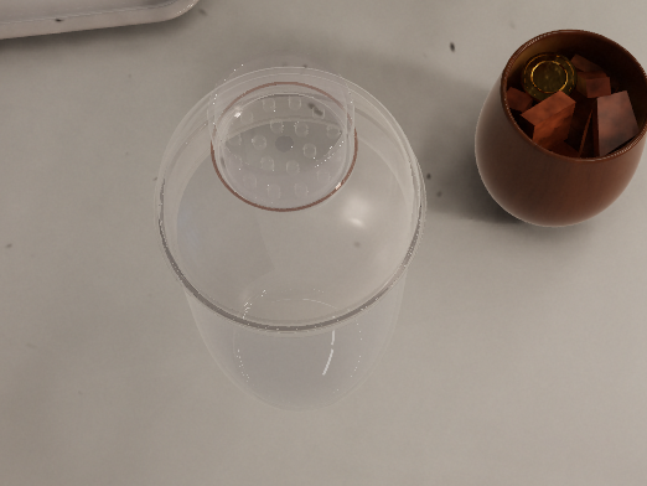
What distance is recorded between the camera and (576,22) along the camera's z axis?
1.826 ft

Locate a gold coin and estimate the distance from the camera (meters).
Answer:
(534, 82), 0.469 meters

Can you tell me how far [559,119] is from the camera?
0.458 meters

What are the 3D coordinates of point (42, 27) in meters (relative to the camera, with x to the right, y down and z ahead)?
(-0.140, -0.107, 0.539)

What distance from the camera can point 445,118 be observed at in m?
0.535

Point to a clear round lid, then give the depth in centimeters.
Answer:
(252,270), 30.9 centimeters

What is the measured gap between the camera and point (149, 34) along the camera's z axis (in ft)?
1.818

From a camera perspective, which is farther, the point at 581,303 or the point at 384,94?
the point at 384,94

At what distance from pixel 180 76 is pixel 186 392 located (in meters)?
0.163

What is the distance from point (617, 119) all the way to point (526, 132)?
0.039 m

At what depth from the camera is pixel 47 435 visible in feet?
1.563

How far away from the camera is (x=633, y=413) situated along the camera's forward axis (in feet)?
1.568

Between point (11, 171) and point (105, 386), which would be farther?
point (11, 171)

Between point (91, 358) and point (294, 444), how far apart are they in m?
0.099

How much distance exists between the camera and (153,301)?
0.499m

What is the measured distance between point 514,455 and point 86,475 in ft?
0.610

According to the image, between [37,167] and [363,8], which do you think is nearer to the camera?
[37,167]

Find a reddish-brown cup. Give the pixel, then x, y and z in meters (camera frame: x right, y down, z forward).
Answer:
(522,194), at (0.088, -0.022, 0.468)

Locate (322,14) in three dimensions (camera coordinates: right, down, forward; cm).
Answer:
(0.0, -12.0, 55.9)

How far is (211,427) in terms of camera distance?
477 mm
